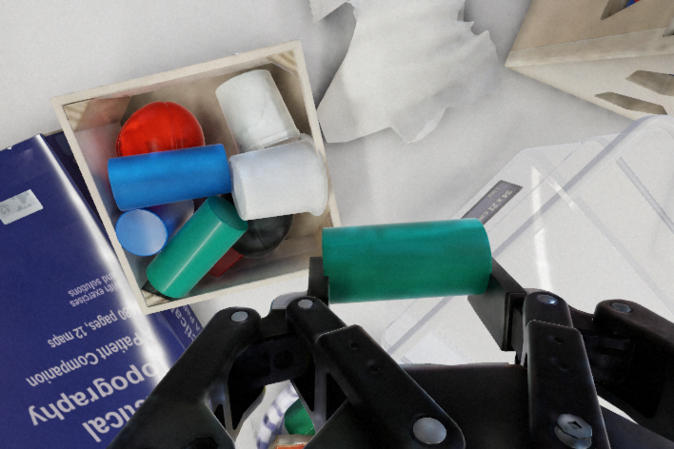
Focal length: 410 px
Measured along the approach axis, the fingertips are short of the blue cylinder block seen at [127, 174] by 2.2 inches.
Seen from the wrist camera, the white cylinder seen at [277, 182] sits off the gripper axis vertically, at 1.0 inches up.
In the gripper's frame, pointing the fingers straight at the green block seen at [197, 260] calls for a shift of 4.1 inches to the left and 0.8 inches down.
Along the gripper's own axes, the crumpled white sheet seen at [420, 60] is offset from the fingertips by 1.2 inches to the right, 3.6 inches up and 4.3 inches forward.
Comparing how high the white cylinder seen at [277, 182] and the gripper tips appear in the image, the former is higher.
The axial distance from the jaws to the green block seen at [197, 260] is 2.4 inches.
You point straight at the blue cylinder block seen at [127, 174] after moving 5.2 inches to the left and 1.2 inches up.
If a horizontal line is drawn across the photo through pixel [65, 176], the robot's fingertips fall below it.
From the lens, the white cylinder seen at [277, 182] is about 8.6 inches away.
